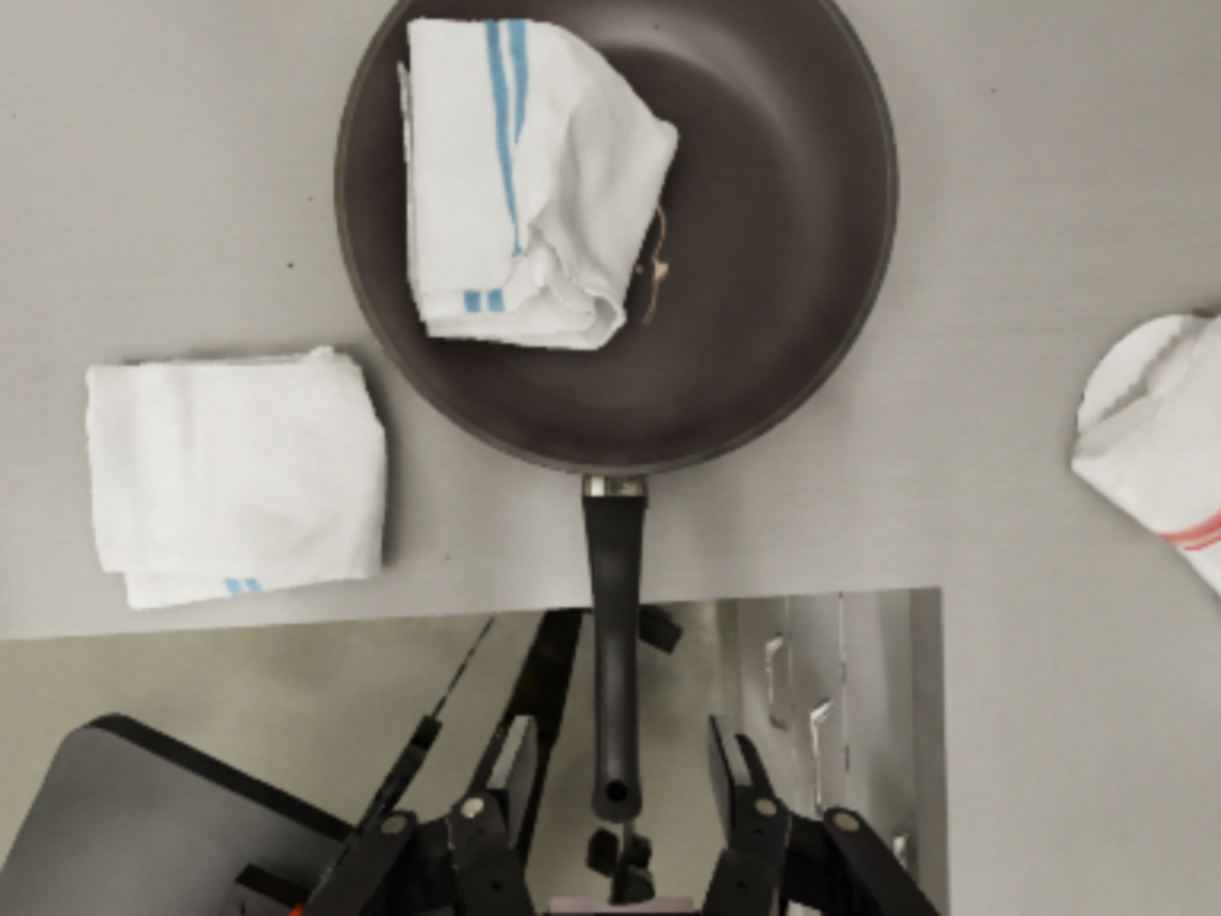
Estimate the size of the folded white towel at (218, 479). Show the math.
Physical size ≈ 18.9 cm
Opposite edges: (92, 490), (384, 465)
Apparent size = √((384 − 92)² + (490 − 465)²) = 293 px
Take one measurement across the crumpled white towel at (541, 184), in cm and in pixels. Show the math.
Physical size ≈ 14.7 cm
Opposite edges: (407, 184), (661, 184)
Apparent size = 661 − 407 = 254 px
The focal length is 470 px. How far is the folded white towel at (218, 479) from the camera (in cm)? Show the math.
Distance = focal length × physical size / apparent size = 470 × 18.9 / 293 = 30.3 cm
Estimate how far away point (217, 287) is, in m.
0.320
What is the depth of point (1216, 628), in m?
0.333
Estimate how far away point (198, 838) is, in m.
0.303
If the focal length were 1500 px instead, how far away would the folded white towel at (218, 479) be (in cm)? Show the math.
Distance = focal length × physical size / apparent size = 1500 × 18.9 / 293 = 96.8 cm
